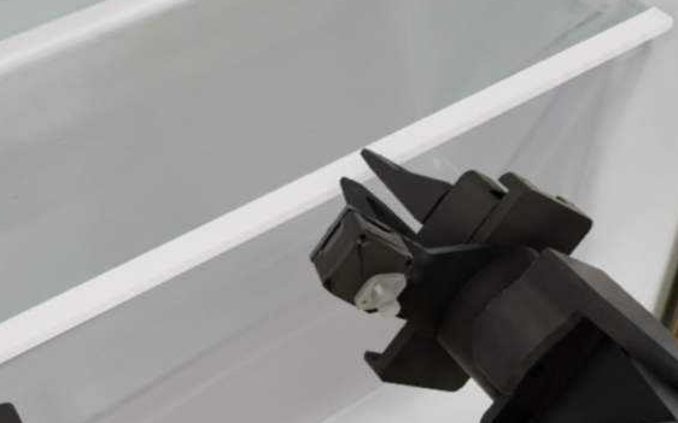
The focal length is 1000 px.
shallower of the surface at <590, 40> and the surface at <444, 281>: the surface at <444, 281>
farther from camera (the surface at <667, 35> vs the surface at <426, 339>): the surface at <667, 35>
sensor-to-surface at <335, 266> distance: 34cm
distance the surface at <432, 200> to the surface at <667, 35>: 25cm
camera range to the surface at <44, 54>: 42cm
